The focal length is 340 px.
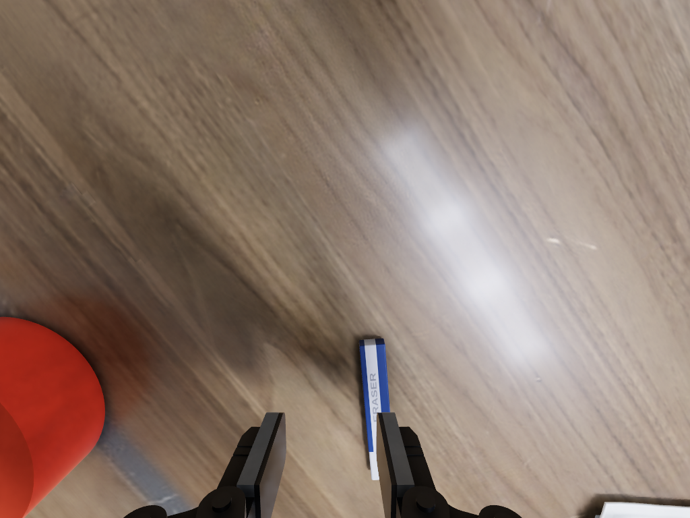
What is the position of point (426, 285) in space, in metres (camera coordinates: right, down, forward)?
(0.039, 0.013, 0.161)

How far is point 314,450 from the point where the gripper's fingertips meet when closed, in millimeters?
61

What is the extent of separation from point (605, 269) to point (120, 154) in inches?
9.07

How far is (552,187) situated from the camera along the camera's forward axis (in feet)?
0.499

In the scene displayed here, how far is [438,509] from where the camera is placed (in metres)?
0.087

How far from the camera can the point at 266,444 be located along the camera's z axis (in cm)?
11.2

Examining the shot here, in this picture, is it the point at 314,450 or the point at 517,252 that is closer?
the point at 517,252

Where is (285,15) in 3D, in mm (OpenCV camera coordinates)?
(-25, -102, 140)

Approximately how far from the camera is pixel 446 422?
0.574 ft

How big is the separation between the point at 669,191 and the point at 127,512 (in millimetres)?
320

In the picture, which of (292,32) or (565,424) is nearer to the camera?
(292,32)

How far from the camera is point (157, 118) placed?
5.85 inches

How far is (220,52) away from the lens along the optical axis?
143 millimetres

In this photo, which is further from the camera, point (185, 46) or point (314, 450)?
point (314, 450)

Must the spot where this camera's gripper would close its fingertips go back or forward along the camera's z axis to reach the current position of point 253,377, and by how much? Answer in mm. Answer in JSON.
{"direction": "forward", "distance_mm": 43}

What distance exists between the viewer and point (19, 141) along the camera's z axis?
151 mm

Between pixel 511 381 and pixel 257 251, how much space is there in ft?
0.467

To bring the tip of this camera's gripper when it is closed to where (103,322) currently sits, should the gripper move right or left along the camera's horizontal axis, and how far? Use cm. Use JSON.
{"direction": "left", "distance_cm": 11.4}

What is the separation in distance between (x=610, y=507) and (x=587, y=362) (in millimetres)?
82

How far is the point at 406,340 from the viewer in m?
0.167

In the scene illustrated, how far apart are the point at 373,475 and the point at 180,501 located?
0.357 ft

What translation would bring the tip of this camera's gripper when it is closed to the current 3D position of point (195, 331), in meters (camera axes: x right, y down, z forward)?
(-0.069, -0.034, 0.039)

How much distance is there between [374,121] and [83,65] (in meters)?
0.128

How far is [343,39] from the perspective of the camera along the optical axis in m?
0.142

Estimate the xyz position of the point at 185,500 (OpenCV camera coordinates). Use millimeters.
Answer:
(-88, 133, 186)
